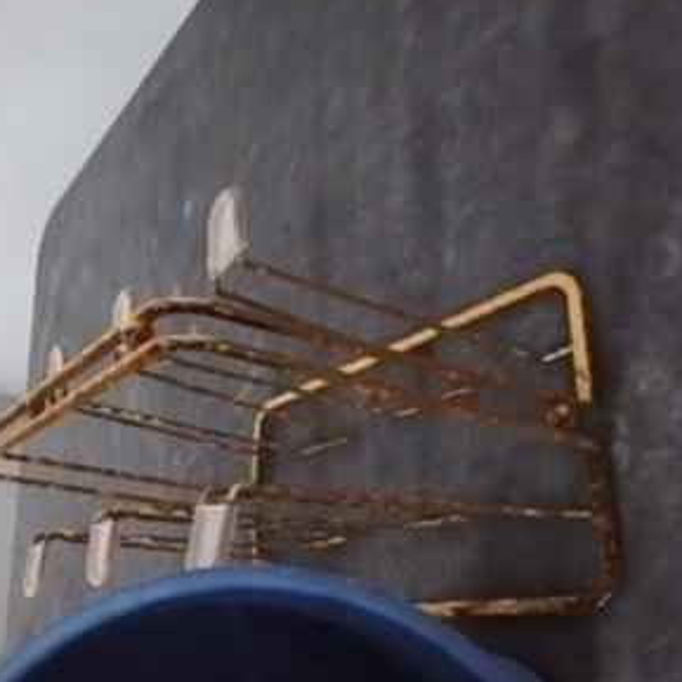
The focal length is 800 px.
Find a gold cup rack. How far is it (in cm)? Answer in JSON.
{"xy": [206, 527], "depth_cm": 23.5}
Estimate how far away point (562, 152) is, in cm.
32.4
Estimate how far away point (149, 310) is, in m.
0.21
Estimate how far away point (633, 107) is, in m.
0.30
